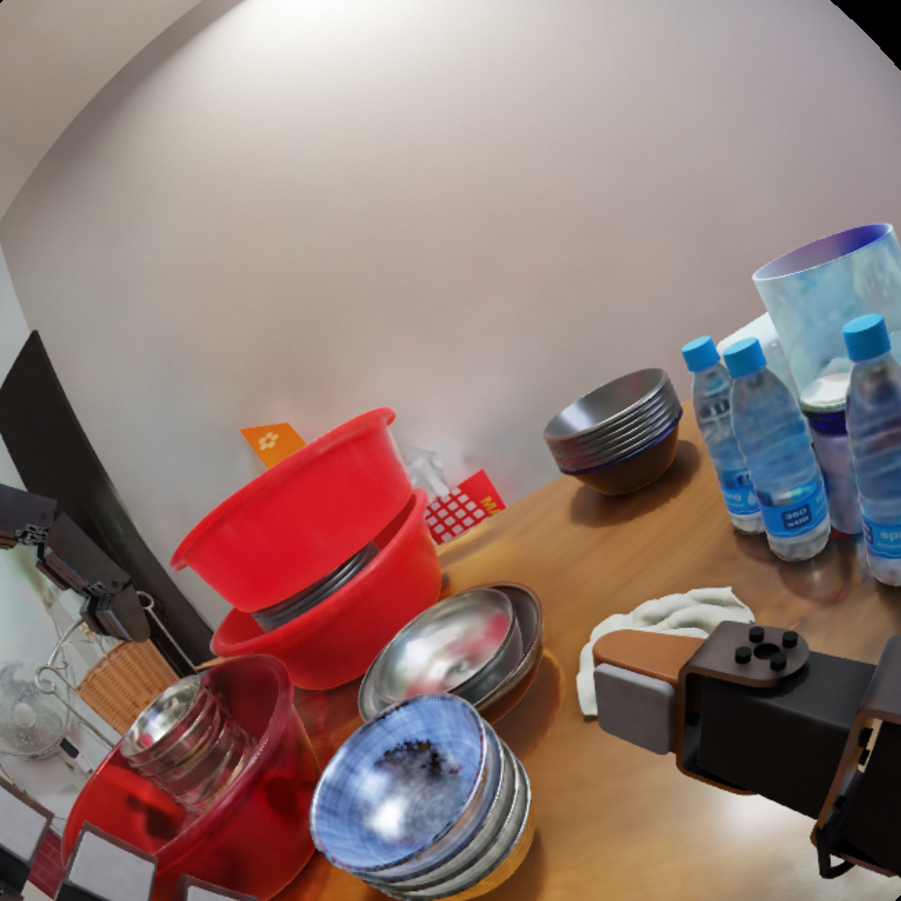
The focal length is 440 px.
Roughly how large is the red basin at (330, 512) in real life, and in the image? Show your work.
Actual size ≈ 30.8 cm
Edge pixels: (205, 583), (400, 453)
Apparent size = √((400 - 205)² + (583 - 453)²) = 234 px
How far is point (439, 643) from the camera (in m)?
0.428
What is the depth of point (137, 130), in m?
0.953
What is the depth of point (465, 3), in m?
0.755
